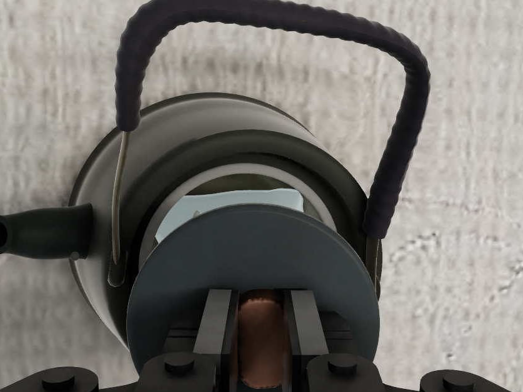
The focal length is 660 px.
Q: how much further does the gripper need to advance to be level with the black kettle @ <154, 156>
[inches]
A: 1.6 in
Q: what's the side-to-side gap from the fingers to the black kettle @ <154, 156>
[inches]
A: 1.1 in left
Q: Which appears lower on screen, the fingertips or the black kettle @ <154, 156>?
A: the fingertips
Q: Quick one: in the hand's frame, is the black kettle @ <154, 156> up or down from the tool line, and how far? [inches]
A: 1.4 in up
